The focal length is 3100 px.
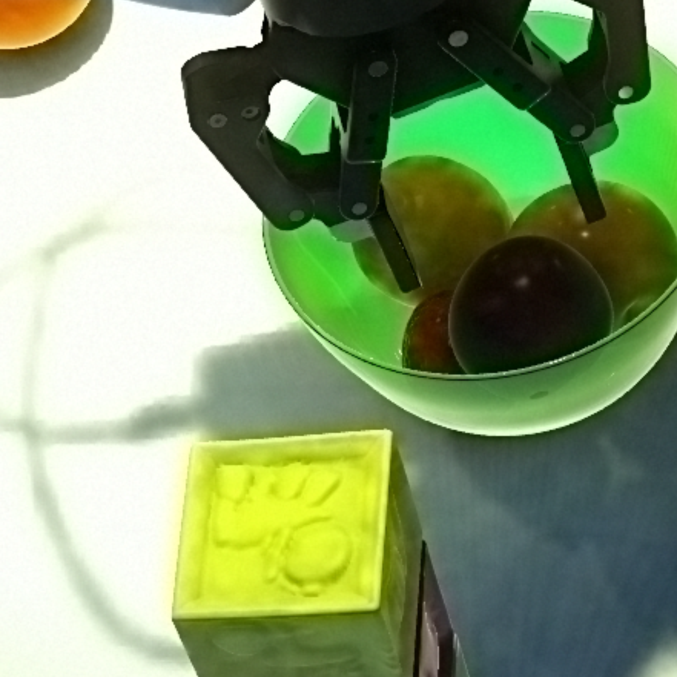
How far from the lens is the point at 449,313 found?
3.315ft

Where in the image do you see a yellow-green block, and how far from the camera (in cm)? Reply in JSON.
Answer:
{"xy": [278, 527], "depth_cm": 81.0}

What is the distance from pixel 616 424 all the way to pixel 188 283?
0.173 m

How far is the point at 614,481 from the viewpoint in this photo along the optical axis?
3.426 feet

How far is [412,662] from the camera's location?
2.746 ft

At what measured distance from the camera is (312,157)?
956 millimetres

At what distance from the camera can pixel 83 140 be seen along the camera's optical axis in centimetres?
117.9

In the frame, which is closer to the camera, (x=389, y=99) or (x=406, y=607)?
(x=406, y=607)

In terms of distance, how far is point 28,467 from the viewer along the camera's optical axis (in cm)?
109.8

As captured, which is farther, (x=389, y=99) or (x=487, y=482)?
(x=487, y=482)

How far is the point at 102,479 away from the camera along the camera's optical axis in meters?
1.088

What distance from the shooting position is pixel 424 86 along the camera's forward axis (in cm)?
92.3

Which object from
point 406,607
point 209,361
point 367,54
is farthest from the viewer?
point 209,361

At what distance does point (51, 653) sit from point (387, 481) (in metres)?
0.275

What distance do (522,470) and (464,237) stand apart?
0.082 metres

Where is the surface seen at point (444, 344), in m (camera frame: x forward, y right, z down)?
(1.032, 0.035, 0.002)

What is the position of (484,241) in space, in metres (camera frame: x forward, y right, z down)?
(1.053, 0.050, -0.033)

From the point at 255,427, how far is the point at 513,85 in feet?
0.706
